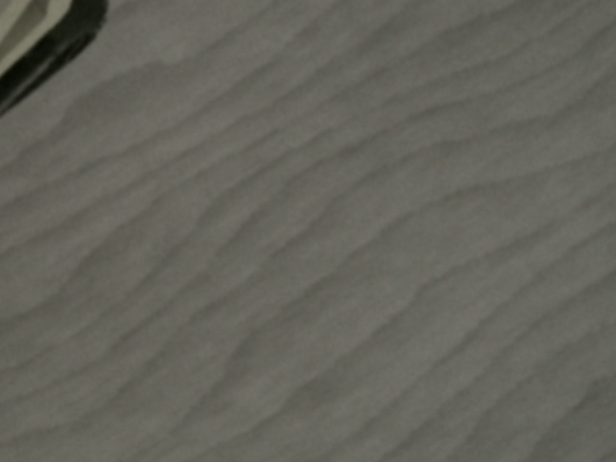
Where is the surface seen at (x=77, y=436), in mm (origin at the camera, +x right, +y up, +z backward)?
(-25, -22, -486)

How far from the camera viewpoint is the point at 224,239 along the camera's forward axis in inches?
19.37

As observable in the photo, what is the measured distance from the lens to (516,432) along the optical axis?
1.612ft

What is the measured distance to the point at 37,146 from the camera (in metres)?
0.49

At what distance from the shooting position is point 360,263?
19.42 inches

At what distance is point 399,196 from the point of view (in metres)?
0.49

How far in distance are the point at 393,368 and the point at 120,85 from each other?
44mm

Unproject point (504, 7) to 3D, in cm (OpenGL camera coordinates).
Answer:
(2.2, 2.5, -50.1)

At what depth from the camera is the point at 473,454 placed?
1.608 ft

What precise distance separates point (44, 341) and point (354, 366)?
3.4cm

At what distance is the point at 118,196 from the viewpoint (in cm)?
49.2

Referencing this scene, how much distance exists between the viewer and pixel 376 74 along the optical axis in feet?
1.63

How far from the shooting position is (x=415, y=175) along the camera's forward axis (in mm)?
496

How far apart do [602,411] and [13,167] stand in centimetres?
7.1

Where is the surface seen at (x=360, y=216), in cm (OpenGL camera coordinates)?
(0.6, 0.2, -49.4)
